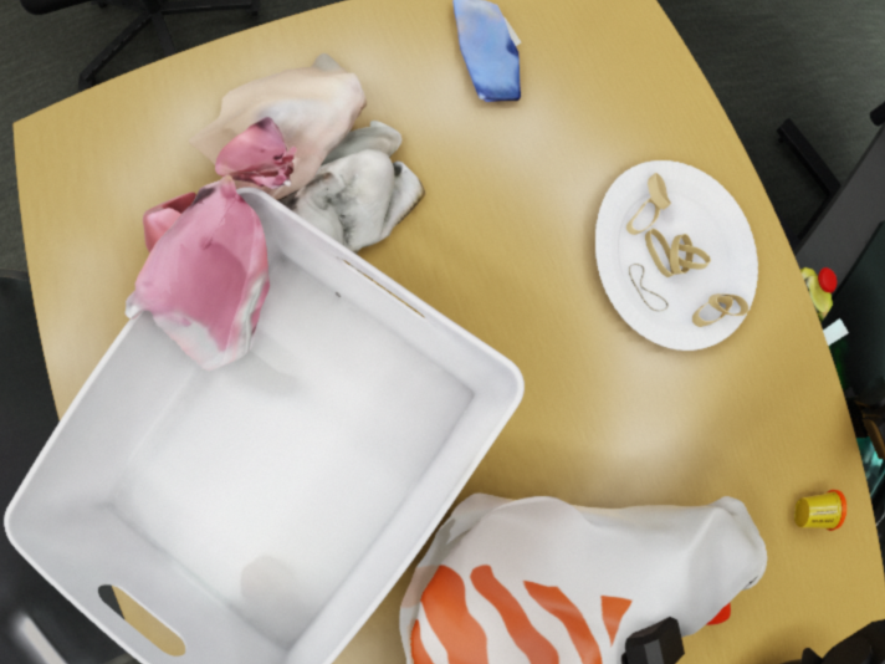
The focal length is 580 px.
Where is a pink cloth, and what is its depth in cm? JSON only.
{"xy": [213, 248], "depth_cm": 44.8}
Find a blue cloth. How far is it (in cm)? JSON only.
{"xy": [499, 76], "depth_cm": 65.1}
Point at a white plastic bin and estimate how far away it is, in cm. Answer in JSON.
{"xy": [158, 475], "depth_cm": 56.2}
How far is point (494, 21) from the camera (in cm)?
67.2
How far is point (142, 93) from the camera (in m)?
0.664
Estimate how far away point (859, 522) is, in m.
0.552
